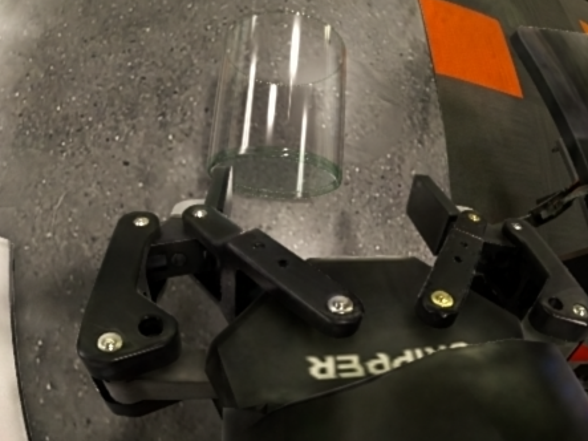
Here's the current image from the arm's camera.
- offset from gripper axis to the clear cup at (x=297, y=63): Left: 0.9 cm, up: 5.1 cm
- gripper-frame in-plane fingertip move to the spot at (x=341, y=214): Right: 2.5 cm, down: 5.1 cm
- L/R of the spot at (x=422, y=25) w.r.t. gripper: Right
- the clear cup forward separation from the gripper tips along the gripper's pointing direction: 3.0 cm
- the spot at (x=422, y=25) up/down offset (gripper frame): Up: 7.5 cm
